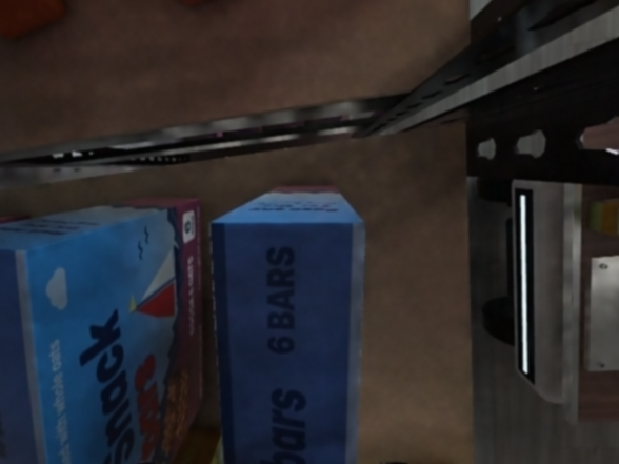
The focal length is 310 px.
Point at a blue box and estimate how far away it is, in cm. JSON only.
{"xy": [303, 337], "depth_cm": 7.7}
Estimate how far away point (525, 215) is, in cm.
58.9
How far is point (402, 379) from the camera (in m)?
0.222
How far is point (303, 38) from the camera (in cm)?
18.7
